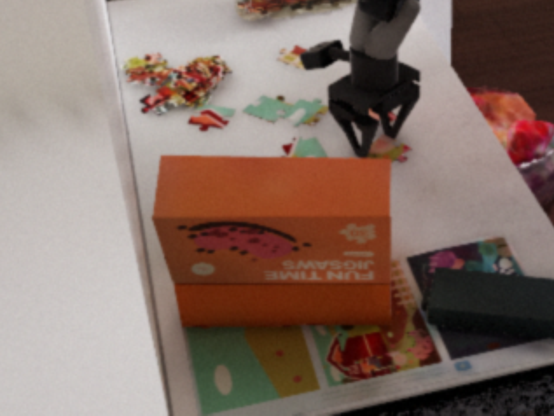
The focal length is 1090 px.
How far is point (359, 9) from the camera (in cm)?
127.7
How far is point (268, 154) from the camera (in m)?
1.366
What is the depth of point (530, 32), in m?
3.062
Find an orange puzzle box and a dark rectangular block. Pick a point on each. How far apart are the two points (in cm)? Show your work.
Orange puzzle box: pixel (322, 268), depth ~ 106.2 cm
Dark rectangular block: pixel (458, 296), depth ~ 111.3 cm
Difference in the image plane ~ 14.2 cm
Depth difference = 111.3 - 106.2 = 5.1 cm
Straight-line distance = sqrt(difference in the image plane**2 + depth difference**2) = sqrt(14.2**2 + 5.1**2) = 15.1 cm
